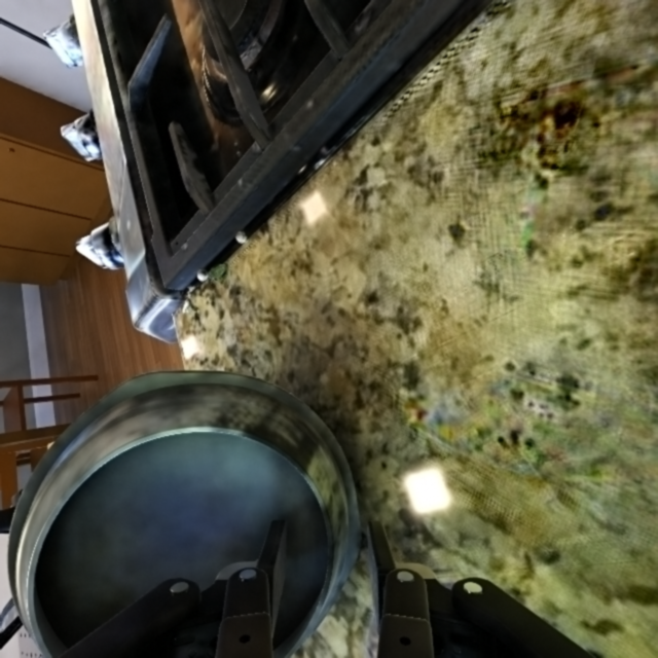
Distance of the stove knob at column 81, row 126 from the lens?
A: 8.1 cm
B: 37.3 cm
C: 17.4 cm
D: 3.8 cm
Answer:
B: 37.3 cm
Would you say the surface at column 193, row 555 sits under 7 cm away from the camera?
A: No
B: Yes
Answer:
A: No
Could you tell me how far apart the stovetop at column 392, row 35 and the stove knob at column 81, row 126 really are?
A: 17.5 cm
B: 35.9 cm
C: 8.5 cm
Answer:
B: 35.9 cm
Depth reading at the stovetop at column 392, row 35?
A: 15.4 cm
B: 8.2 cm
Answer:
A: 15.4 cm
How much further away from here is the surface at column 15, row 620 than the surface at column 203, row 412?
A: 15.7 cm
B: 7.8 cm
C: 31.6 cm
Answer:
C: 31.6 cm
